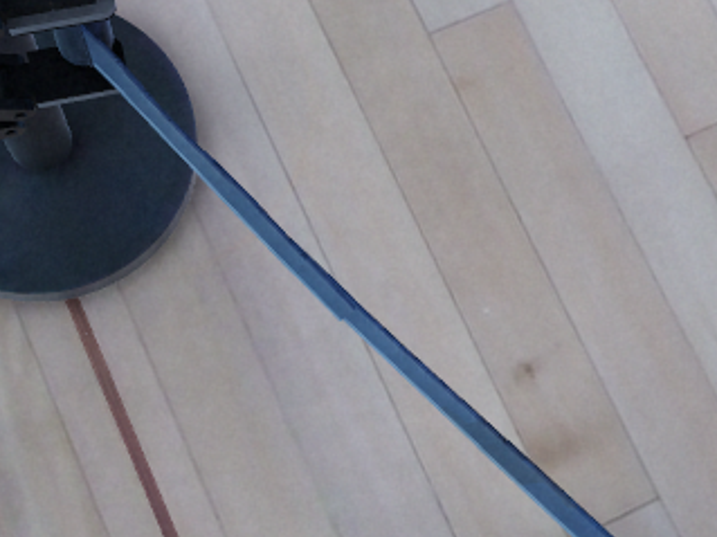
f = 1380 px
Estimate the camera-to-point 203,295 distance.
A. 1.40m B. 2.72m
A.
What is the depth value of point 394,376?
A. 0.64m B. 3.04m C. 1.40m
C.
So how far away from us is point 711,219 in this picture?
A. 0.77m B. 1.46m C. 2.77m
B.
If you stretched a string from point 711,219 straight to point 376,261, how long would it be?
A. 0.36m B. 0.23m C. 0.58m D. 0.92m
A.
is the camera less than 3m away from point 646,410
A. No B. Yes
B.
